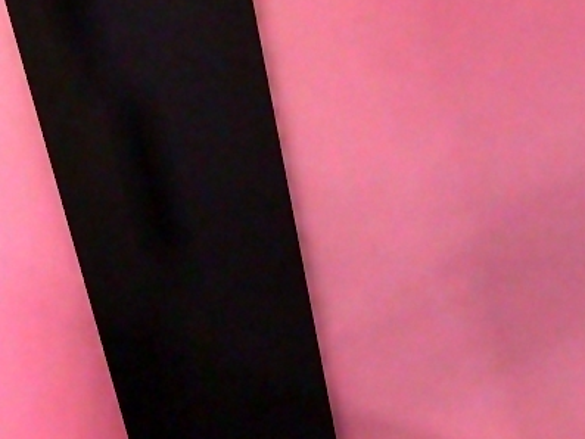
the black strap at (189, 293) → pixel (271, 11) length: 2.2 cm
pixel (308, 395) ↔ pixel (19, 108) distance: 3.1 cm
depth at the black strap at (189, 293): 7.8 cm
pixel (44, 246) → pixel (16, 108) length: 1.1 cm
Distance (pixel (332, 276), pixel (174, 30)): 2.3 cm
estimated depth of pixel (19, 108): 7.5 cm
